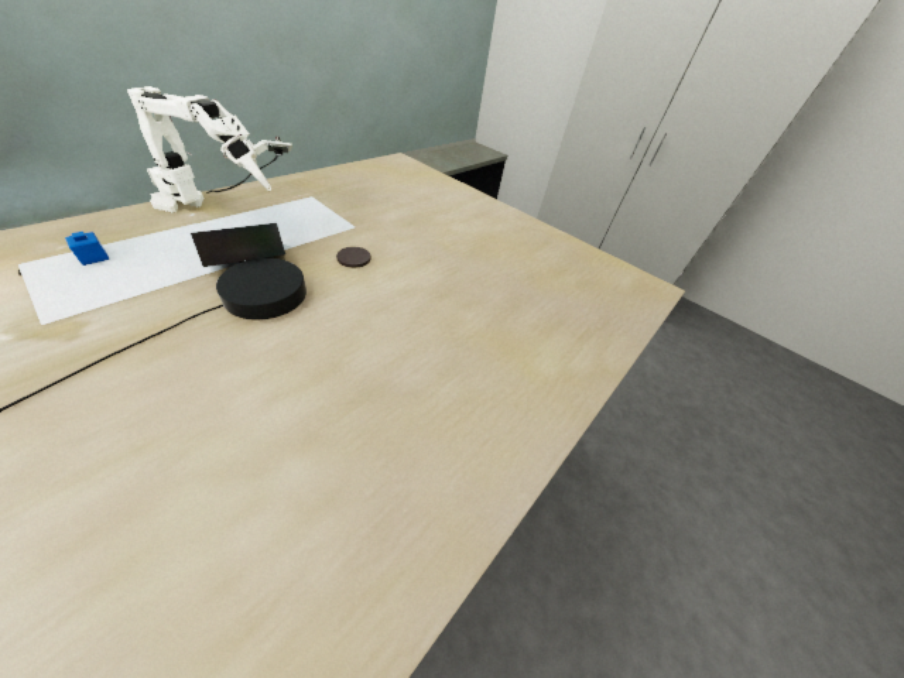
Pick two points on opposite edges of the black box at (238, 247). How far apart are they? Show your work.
True size: about 6.3 cm
Edge pixels: (236, 227), (240, 261)
Size in the image = sqrt((240 - 236)^2 + (261 - 227)^2) = 34 px
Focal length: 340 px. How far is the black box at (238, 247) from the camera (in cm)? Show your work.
Depth = focal length * true size / size in the image = 340 * 6.3 / 34 = 63.0 cm
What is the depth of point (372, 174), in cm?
115.4
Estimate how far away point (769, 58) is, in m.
1.279
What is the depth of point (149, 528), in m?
0.383
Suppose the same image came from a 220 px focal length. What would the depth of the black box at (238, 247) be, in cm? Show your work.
Depth = focal length * true size / size in the image = 220 * 6.3 / 34 = 40.8 cm
